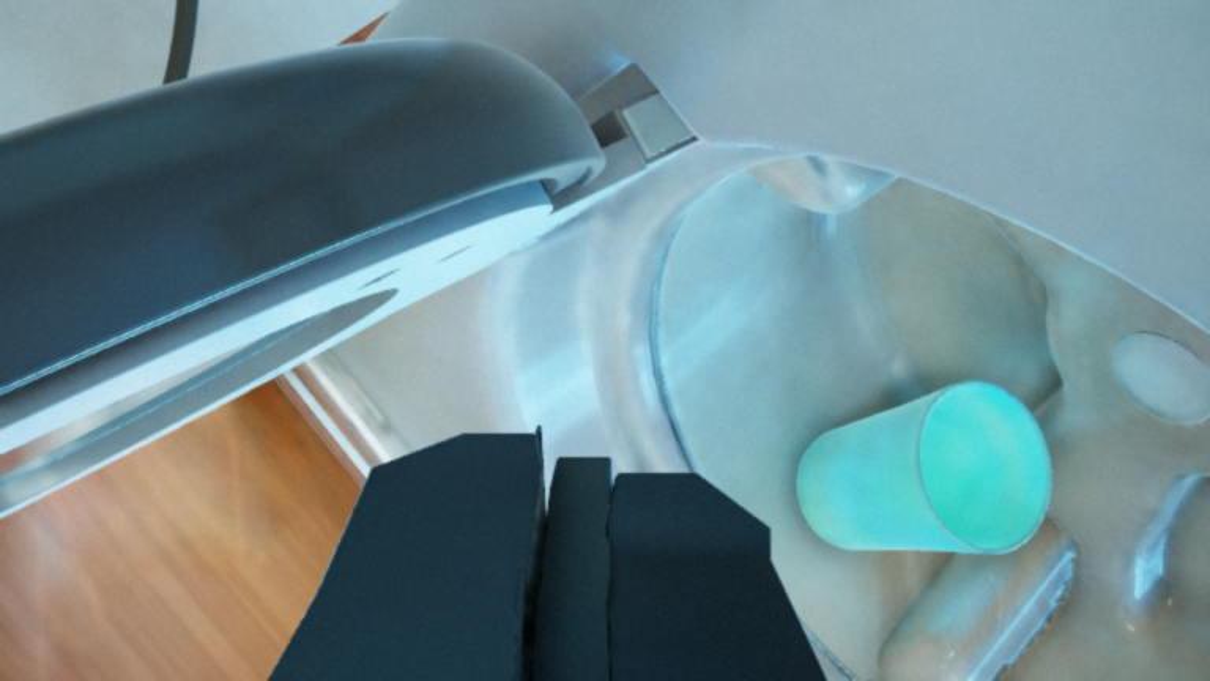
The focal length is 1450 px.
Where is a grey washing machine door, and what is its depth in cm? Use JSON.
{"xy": [194, 265], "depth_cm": 14.0}
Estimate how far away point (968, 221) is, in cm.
41.9
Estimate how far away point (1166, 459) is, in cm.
39.9
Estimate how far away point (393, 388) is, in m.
0.440
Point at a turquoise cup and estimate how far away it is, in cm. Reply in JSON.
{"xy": [919, 484], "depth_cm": 39.3}
